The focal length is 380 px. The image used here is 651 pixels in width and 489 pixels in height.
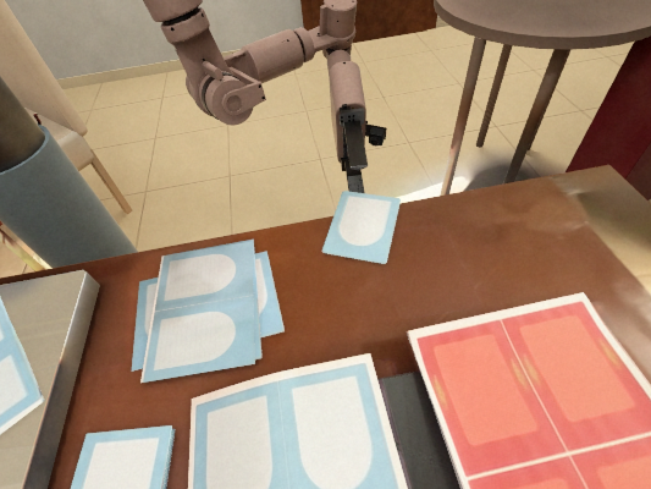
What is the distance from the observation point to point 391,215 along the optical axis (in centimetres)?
59.4

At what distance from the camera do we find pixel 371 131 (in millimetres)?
631

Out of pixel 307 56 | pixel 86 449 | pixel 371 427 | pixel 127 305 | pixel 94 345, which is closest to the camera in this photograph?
pixel 371 427

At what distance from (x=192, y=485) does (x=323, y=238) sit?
1.138 ft

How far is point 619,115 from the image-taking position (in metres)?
1.214

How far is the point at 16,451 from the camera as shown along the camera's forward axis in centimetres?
37.6

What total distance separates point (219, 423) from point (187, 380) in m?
0.079

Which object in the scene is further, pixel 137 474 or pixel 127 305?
pixel 127 305

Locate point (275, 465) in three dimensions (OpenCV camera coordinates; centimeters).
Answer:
(-4.8, 21.2, 36.1)

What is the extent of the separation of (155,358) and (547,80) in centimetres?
121.8

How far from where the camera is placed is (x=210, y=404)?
417 millimetres

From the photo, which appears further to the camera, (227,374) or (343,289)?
(343,289)

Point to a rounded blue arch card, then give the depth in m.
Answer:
[357, 236], 0.572 m

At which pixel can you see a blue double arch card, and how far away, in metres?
(203, 340), 0.478 metres

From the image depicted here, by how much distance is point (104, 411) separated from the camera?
0.436 metres

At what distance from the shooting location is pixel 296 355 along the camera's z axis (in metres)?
0.462

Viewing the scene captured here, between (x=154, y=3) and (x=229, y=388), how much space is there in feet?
1.605

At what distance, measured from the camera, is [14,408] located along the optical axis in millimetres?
402

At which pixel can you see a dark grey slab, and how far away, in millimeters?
[421,430], 377 millimeters

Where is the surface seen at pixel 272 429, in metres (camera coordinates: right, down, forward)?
(-0.053, 0.188, 0.381)
